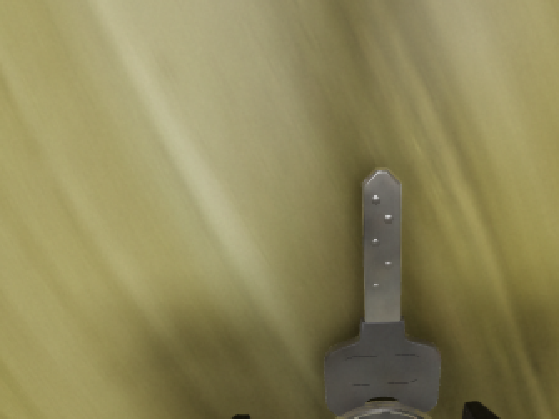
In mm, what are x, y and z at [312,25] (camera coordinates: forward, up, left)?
(96, 33, -6)

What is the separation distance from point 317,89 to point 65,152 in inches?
2.15

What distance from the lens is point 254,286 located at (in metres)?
0.116

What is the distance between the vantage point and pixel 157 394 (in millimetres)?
131

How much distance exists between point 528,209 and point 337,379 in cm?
5.6

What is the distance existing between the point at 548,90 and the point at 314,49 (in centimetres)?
4.6

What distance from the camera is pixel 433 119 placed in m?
0.100

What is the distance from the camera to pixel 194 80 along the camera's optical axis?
4.02 inches

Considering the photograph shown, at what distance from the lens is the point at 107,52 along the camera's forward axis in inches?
4.01

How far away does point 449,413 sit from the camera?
12.4cm

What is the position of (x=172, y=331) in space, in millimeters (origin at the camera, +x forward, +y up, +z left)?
(123, -28, 25)

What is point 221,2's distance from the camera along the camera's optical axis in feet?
0.316

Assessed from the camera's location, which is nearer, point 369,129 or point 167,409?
point 369,129

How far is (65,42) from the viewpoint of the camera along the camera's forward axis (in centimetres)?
10.2

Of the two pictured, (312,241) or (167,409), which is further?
(167,409)

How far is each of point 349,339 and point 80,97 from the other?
0.076 meters

